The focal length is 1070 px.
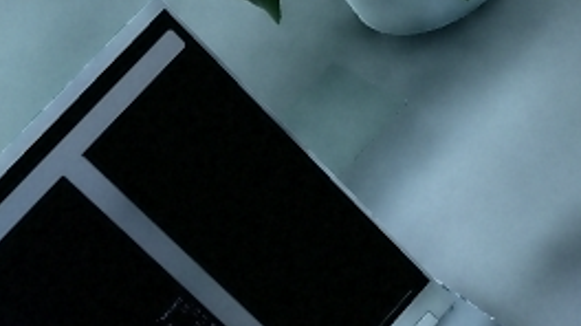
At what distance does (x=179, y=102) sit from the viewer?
56.0cm

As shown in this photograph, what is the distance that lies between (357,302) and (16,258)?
188mm

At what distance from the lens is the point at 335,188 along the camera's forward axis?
589 millimetres

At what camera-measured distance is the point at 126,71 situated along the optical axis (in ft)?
1.807

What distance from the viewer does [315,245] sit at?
587 mm

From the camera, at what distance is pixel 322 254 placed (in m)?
0.589

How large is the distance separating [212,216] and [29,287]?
102mm

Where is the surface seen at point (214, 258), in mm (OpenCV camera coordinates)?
(-41, 51, 570)

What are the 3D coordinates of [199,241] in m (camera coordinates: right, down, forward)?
(-0.049, 0.042, 0.567)

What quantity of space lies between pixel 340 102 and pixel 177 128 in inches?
10.19

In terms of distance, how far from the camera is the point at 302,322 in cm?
58.8

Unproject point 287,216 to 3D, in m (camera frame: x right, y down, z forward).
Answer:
(-0.002, 0.029, 0.581)

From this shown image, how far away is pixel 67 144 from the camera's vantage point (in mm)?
543

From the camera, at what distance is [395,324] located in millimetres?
605

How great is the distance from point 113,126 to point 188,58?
0.174 feet

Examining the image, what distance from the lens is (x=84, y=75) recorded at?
54.4cm
